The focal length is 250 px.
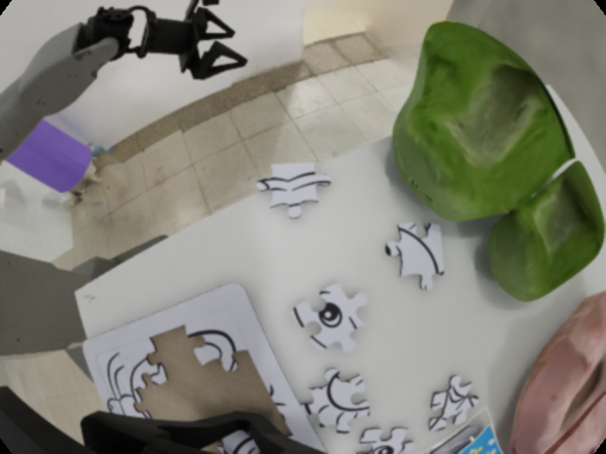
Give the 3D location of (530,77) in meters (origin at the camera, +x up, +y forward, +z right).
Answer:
(0.083, 0.082, 0.126)

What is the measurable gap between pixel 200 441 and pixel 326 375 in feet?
0.232

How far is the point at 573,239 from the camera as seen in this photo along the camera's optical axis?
9.1cm

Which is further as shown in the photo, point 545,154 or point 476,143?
point 476,143

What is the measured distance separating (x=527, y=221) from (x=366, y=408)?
0.426 ft

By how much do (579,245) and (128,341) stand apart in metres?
0.273

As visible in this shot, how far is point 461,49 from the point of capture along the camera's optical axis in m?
0.092

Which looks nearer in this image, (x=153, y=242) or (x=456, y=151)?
(x=456, y=151)

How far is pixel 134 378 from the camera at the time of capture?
10.8 centimetres

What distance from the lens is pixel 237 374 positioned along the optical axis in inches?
4.49

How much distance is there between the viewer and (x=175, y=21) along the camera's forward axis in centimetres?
25.0

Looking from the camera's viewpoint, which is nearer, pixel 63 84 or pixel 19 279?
pixel 63 84

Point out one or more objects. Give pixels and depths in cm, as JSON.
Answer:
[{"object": "green block", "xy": [540, 239], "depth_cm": 8.6}]

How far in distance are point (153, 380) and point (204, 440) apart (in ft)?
0.230

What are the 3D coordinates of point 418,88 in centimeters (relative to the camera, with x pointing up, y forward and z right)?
(8.4, 12.7, 7.0)

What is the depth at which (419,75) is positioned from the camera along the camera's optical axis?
124 mm

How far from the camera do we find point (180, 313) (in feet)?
0.394

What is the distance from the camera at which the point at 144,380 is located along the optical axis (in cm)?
11.0
